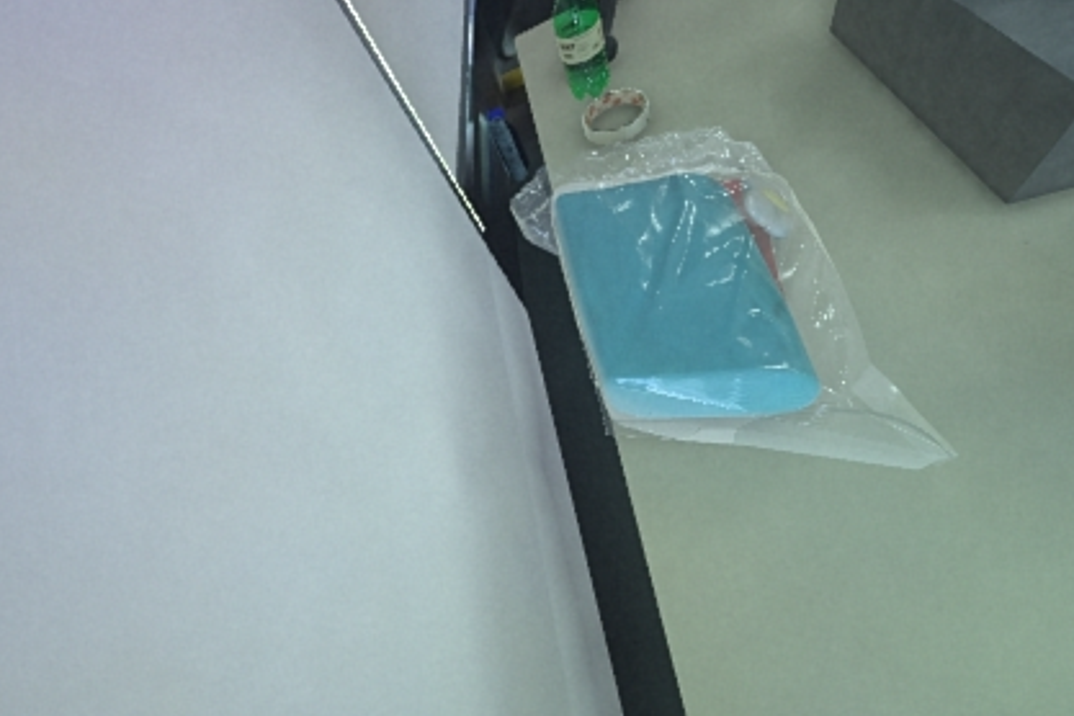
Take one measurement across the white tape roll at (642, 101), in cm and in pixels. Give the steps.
Physical size ≈ 9.1 cm
Edges: (582, 117), (649, 117)
Apparent size = 649 − 582 = 67 px
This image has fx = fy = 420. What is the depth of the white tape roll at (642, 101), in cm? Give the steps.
Distance from the camera = focal length × physical size / apparent size = 420 × 9.1 / 67 = 57.0 cm
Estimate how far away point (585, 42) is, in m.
0.539
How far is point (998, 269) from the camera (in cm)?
32.2
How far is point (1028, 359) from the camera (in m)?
0.290
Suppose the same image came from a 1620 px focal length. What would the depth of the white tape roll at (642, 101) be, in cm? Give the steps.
Distance from the camera = focal length × physical size / apparent size = 1620 × 9.1 / 67 = 220.0 cm
